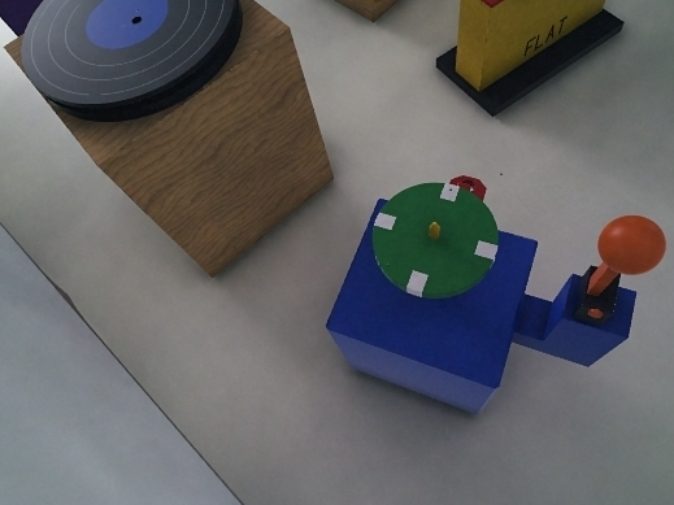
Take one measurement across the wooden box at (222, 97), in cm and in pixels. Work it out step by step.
Actual span ≈ 15.3 cm
Edges: (115, 183), (293, 41)
Span in the image = √((293 − 115)² + (183 − 41)²) = 228 px
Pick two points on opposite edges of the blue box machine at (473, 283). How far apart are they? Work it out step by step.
Actual span ≈ 16.4 cm
Edges: (361, 241), (625, 340)
Span in the image = √((625 − 361)² + (340 − 241)²) = 282 px
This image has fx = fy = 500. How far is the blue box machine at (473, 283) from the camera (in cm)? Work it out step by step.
Distance from the camera = focal length × actual span ÷ span in the image = 500 × 16.4 ÷ 282 = 29.1 cm
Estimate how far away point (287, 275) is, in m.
0.465
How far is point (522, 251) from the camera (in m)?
0.319
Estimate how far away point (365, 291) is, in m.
0.322
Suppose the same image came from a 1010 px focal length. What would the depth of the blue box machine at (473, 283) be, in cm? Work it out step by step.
Distance from the camera = focal length × actual span ÷ span in the image = 1010 × 16.4 ÷ 282 = 58.7 cm
